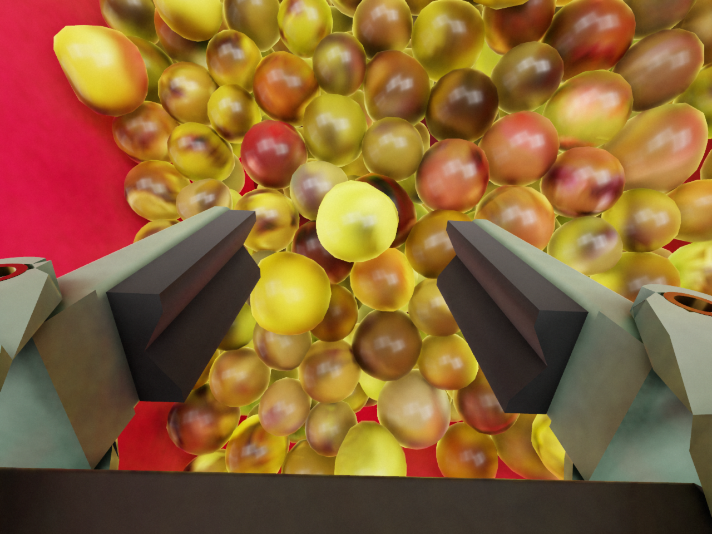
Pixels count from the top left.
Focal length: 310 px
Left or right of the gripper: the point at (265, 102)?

Left

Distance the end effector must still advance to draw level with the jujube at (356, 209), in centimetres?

Approximately 2.4 cm

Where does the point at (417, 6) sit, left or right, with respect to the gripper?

Right

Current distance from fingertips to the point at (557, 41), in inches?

Approximately 6.0 in

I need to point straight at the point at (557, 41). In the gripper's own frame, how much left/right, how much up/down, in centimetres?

Right by 10.0 cm / up by 7.2 cm

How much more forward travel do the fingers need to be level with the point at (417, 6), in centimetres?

Approximately 10.5 cm

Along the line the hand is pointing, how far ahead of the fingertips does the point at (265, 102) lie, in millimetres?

Approximately 88 mm

